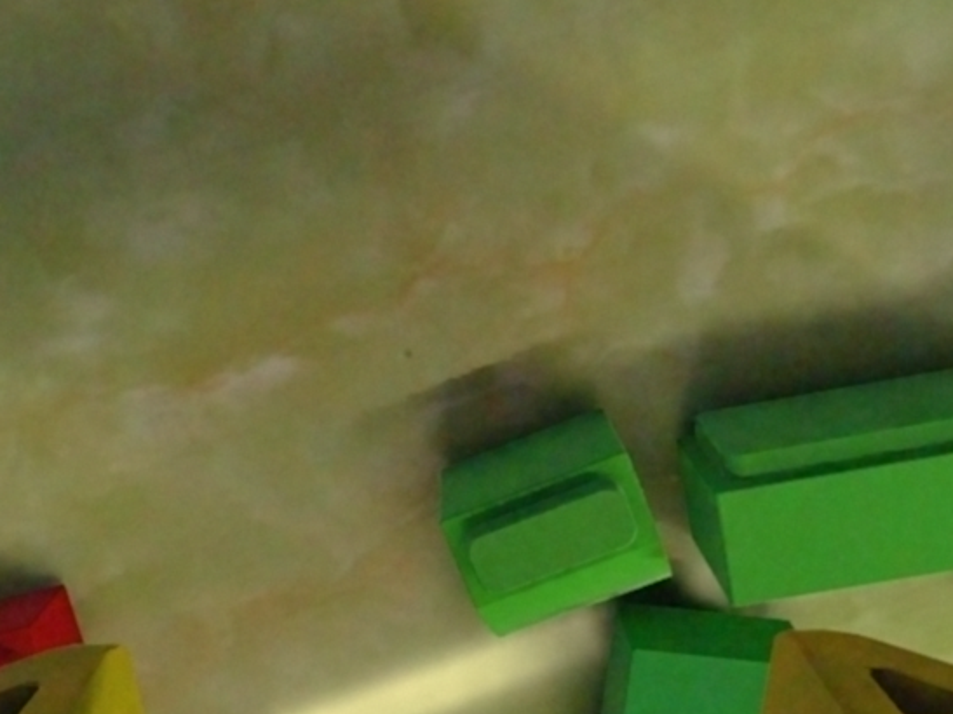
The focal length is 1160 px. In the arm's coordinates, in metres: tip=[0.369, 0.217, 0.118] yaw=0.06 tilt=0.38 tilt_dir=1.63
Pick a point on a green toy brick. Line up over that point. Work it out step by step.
Green toy brick: pixel (504, 521)
Going straight down, the gripper lands at: (450, 364)
Offset right in the picture ≈ 0.008 m
Offset up in the picture ≈ -0.019 m
Picture right, in the arm's axes = (cos(yaw), sin(yaw)) = (cos(0.06), sin(0.06)) = (0.998, 0.060)
Picture up, in the arm's axes = (-sin(yaw), cos(yaw)) = (-0.060, 0.998)
Move = offset right * picture right + offset up * picture up = 0.008 * (0.998, 0.060) + (-0.019) * (-0.060, 0.998) = (0.009, -0.018) m
Target = tip + move = (0.369, 0.217) + (0.009, -0.018) = (0.378, 0.199) m
Distance to move = sqrt(0.009^2 + (-0.018)^2) = 0.02012 m
Already lined up (within 0.02 m)? 0.02012 >= 0.02, so no
